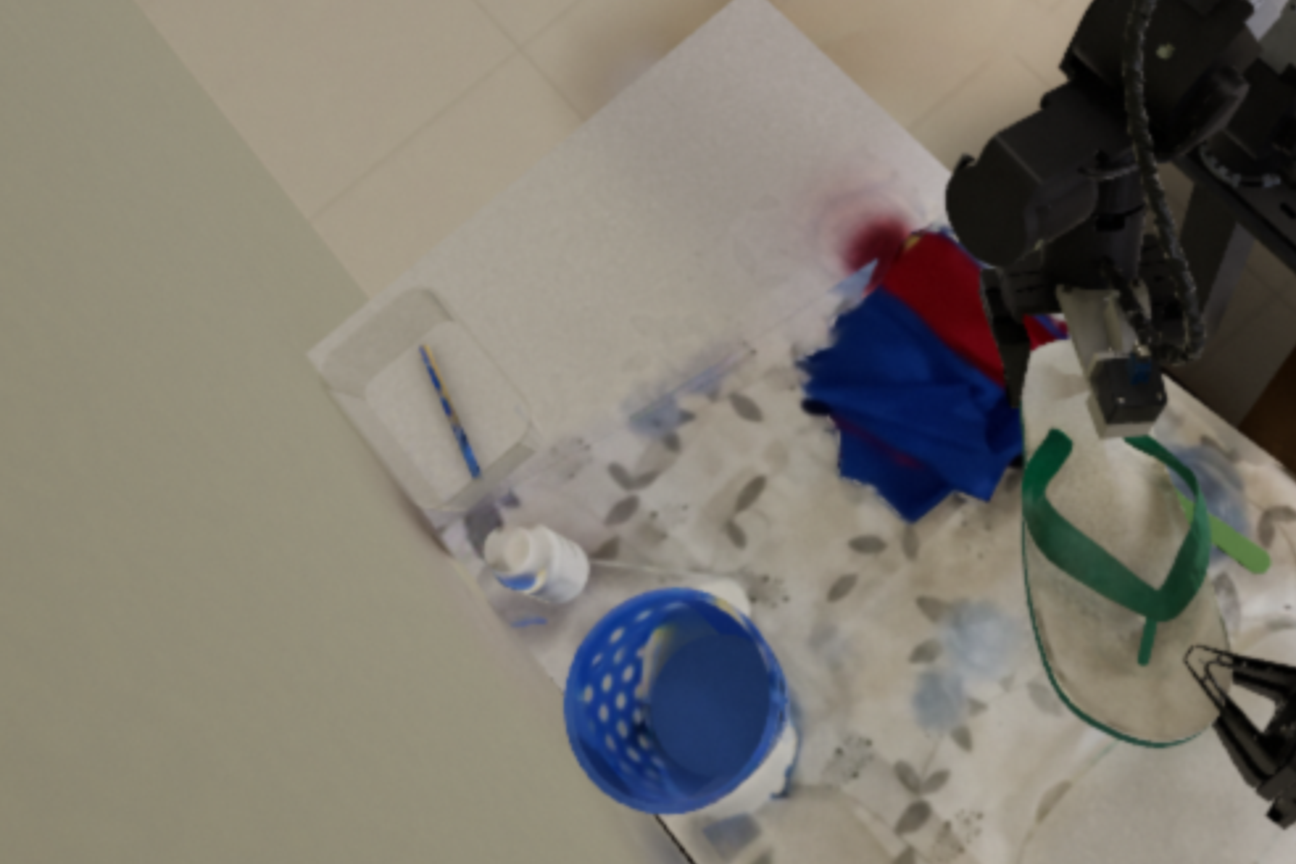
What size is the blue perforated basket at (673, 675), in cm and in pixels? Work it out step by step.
Actual span ≈ 13.8 cm
Opposite edges: (592, 779), (750, 621)
Apparent span = √((750 - 592)² + (779 - 621)²) = 223 px
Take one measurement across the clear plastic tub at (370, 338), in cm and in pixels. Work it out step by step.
Actual span ≈ 15.5 cm
Opposite edges: (363, 324), (494, 484)
Apparent span = √((494 - 363)² + (484 - 324)²) = 207 px
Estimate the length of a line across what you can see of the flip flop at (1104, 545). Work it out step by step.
Actual span ≈ 11.0 cm
Opposite edges: (1022, 559), (1211, 527)
Apparent span = √((1211 - 1022)² + (559 - 527)²) = 192 px
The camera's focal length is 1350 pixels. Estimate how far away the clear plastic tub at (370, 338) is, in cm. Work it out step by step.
Depth = focal length · actual span / apparent span = 1350 · 15.5 / 207 = 101.1 cm
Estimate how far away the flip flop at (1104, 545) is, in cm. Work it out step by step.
Depth = focal length · actual span / apparent span = 1350 · 11.0 / 192 = 77.3 cm
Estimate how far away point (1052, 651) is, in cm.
77.2
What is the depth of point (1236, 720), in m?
0.745
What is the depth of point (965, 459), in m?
0.939
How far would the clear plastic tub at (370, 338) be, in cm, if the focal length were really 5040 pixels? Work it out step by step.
Depth = focal length · actual span / apparent span = 5040 · 15.5 / 207 = 377.4 cm
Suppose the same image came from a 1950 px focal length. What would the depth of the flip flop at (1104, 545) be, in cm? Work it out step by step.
Depth = focal length · actual span / apparent span = 1950 · 11.0 / 192 = 111.7 cm
